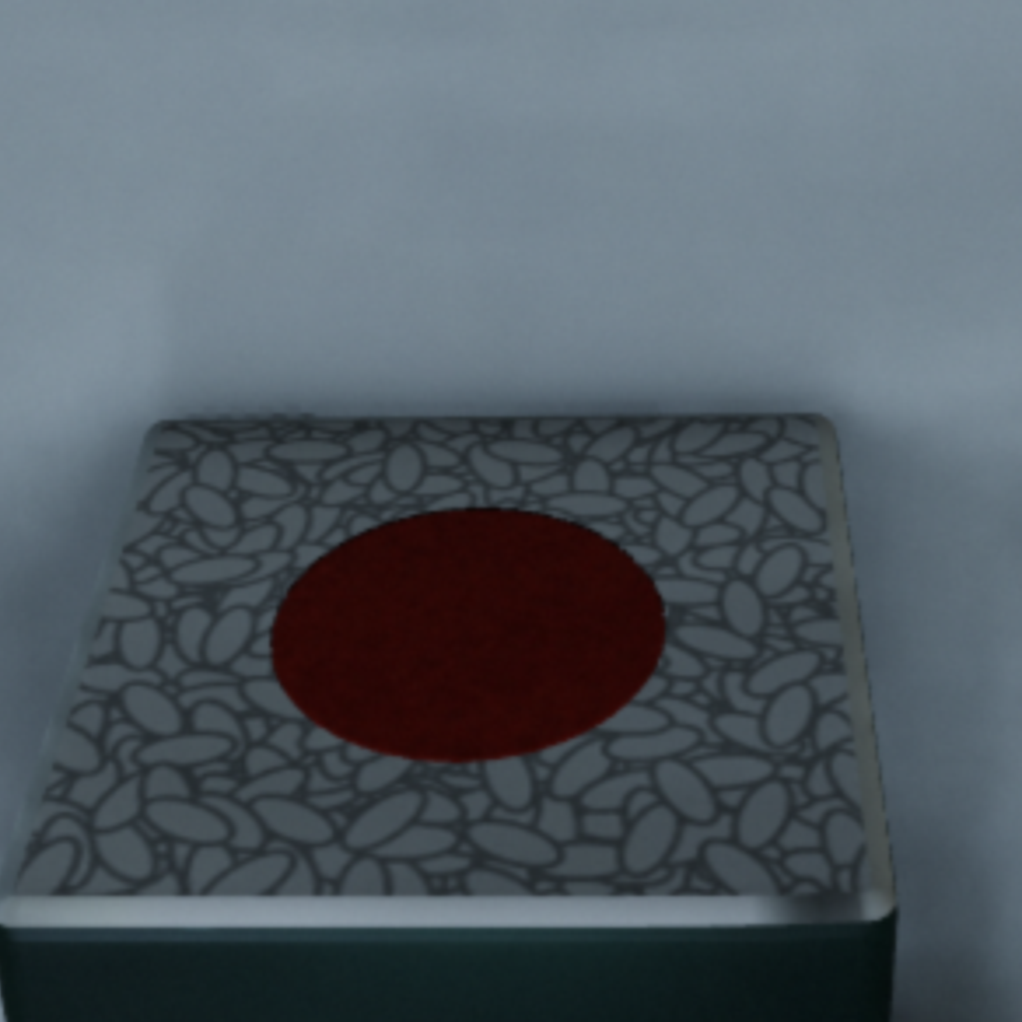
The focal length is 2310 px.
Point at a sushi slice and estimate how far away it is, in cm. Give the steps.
Position in the image: (477, 817)
Edges: (10, 838), (889, 838)
Span in pixels = 889 - 10 = 879 px
Actual span ≈ 3.7 cm
Depth = focal length × actual span / span in pixels = 2310 × 3.7 / 879 = 9.7 cm
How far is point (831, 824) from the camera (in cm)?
9.7
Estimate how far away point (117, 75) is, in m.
0.115
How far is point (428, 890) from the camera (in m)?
0.094
